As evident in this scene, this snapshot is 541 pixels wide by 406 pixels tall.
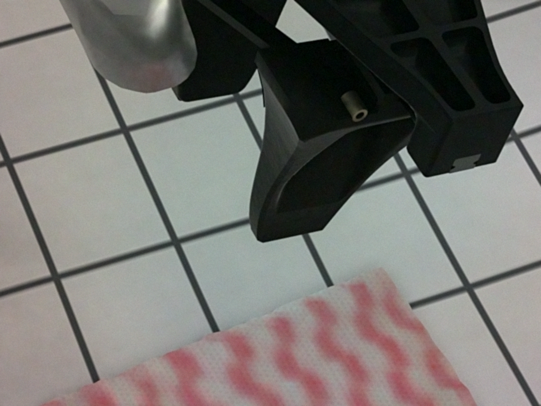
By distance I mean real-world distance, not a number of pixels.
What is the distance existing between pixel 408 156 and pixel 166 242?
0.085 meters

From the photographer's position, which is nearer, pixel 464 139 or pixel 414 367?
pixel 464 139

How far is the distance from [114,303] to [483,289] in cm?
11.3

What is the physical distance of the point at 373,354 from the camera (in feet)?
1.771

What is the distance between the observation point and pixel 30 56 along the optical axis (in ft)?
1.980

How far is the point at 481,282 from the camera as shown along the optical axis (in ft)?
1.833

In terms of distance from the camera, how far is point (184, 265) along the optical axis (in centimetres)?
55.9

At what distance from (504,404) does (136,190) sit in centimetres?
13.4

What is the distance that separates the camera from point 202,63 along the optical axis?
1.617ft

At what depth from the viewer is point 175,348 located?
542mm

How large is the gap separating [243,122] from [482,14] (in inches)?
7.39

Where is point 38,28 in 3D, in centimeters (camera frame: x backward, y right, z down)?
(-61.1, -7.8, -5.9)

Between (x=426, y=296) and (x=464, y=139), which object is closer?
(x=464, y=139)

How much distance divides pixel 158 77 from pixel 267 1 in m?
0.136

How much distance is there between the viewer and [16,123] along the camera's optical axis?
1.927 feet

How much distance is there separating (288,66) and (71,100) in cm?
18.9

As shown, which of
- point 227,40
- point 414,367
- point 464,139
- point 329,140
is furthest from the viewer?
point 414,367

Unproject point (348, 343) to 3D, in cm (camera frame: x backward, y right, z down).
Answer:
(-54.2, 2.3, 4.2)

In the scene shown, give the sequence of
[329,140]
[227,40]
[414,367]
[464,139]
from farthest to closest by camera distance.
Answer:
[414,367], [227,40], [329,140], [464,139]

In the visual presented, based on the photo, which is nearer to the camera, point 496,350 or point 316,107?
point 316,107

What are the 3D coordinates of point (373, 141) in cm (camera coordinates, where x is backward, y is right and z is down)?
(-45.7, 2.6, -1.6)

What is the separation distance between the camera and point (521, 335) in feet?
1.798

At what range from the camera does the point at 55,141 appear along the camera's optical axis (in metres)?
0.584
